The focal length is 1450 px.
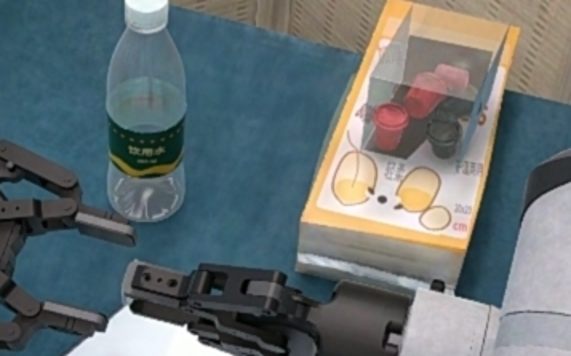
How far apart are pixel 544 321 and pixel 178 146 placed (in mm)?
454

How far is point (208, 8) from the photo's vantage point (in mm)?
1948

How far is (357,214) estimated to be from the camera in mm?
1124

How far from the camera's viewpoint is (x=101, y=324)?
2.934ft

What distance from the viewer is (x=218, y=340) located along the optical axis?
0.938 m

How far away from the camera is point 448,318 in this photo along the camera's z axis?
2.823 feet

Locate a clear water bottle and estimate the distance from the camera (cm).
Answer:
(151, 170), 114.9 cm

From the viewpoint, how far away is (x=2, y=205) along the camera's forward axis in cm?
91.7

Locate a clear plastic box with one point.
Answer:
[423,98]

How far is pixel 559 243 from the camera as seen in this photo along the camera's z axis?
30.77 inches

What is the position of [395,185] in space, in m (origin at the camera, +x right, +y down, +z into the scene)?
(0.087, 0.006, 1.147)

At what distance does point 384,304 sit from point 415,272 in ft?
0.878

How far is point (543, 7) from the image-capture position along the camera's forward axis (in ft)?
5.125

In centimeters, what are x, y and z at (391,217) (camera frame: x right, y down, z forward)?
(8.2, 3.1, 112.4)
